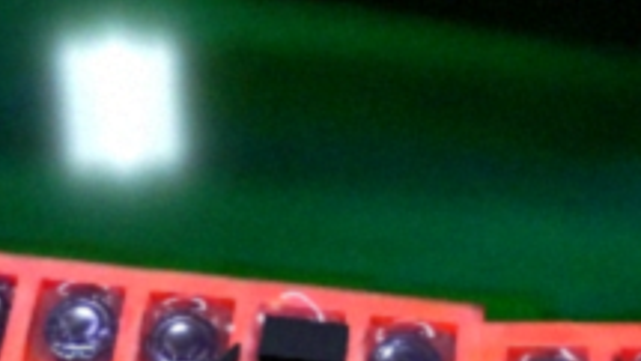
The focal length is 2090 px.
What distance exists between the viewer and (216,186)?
4.665ft

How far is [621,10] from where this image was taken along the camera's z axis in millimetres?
1520

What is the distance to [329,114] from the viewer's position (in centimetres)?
145.9

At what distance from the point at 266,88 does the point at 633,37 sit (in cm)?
26.7

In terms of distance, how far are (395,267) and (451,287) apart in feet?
0.132

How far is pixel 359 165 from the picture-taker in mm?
1435

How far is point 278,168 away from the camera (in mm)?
1432

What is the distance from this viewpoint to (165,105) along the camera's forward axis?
4.788 feet

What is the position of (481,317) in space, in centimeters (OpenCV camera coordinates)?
(10.3, 8.7, 133.5)

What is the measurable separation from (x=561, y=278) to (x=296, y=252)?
0.580ft

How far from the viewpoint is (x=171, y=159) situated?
1434 mm

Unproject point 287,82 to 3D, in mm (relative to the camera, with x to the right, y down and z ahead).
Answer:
(-23, -69, 1474)

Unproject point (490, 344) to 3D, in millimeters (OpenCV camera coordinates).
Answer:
(107, 104, 1324)

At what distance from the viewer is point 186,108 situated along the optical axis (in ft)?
4.785

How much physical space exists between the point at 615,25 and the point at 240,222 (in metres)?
0.319

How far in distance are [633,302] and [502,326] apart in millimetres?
103

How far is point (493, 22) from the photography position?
4.956 feet
